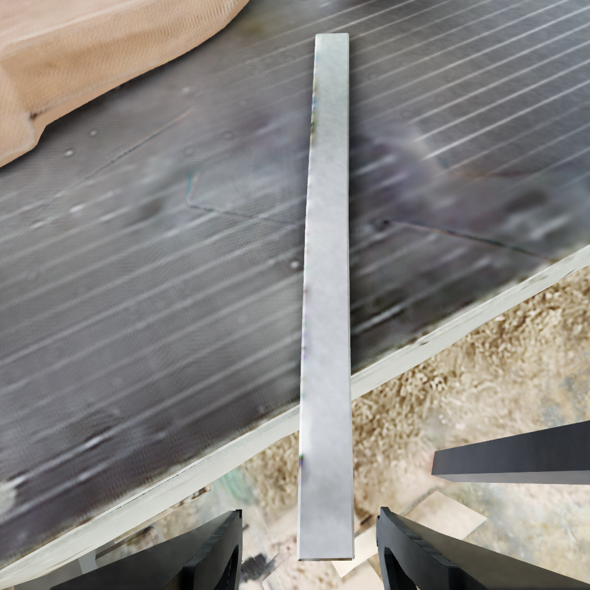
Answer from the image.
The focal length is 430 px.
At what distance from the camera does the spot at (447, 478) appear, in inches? 39
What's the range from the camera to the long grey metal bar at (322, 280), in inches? 7
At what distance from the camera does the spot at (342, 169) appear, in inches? 8
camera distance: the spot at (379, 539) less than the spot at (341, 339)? Yep
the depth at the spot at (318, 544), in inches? 6
